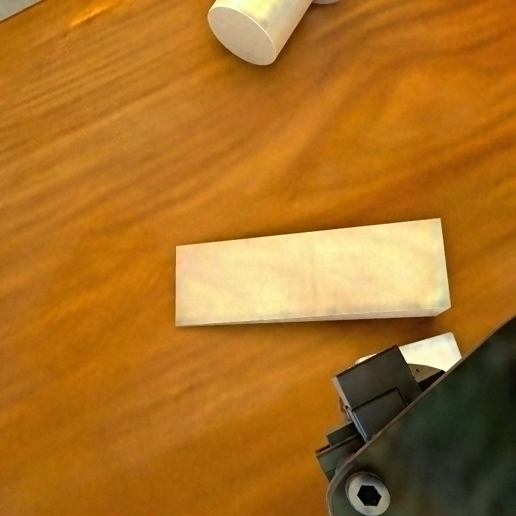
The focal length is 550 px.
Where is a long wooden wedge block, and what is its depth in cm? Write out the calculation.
Location: (211, 293)
Edges: (176, 294), (446, 266)
Span in the image = sqrt((446 - 176)^2 + (294 - 266)^2) = 271 px
True span: about 9.2 cm
Distance = focal length * true span / span in the image = 550 * 9.2 / 271 = 18.7 cm
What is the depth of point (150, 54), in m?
0.222
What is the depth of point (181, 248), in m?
0.199
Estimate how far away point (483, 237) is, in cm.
19.4
